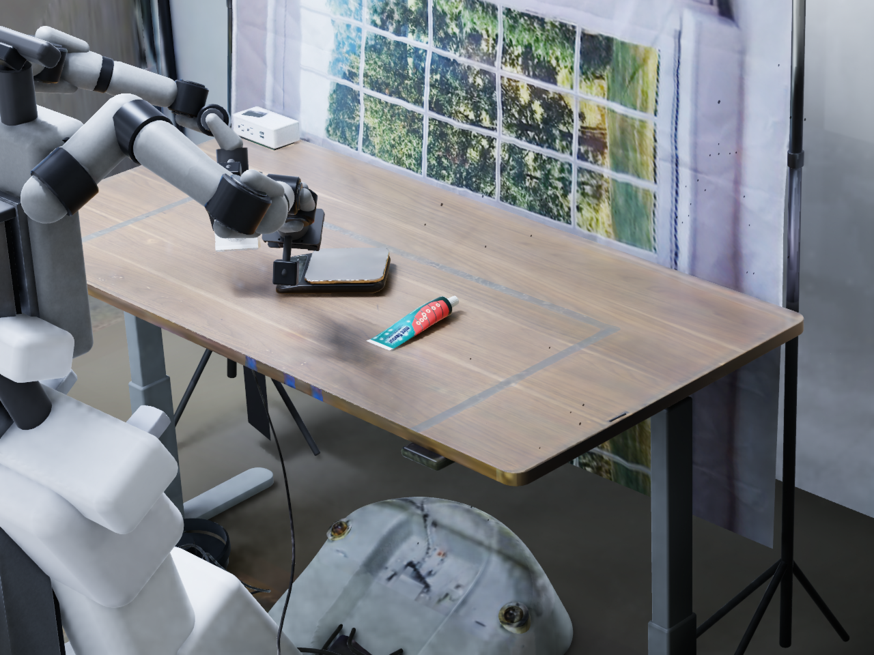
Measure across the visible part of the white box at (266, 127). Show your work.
True size: about 15.8 cm
Opposite edges: (231, 115), (299, 140)
Size in the image = sqrt((299 - 231)^2 + (140 - 115)^2) = 72 px
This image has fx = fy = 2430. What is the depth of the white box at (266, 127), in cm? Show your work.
Distance from the camera = focal length * true size / size in the image = 2430 * 15.8 / 72 = 533.2 cm
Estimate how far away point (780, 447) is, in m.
5.420
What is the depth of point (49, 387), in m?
4.177
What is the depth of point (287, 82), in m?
5.124
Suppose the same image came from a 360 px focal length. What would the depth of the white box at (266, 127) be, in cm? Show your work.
Distance from the camera = focal length * true size / size in the image = 360 * 15.8 / 72 = 79.0 cm
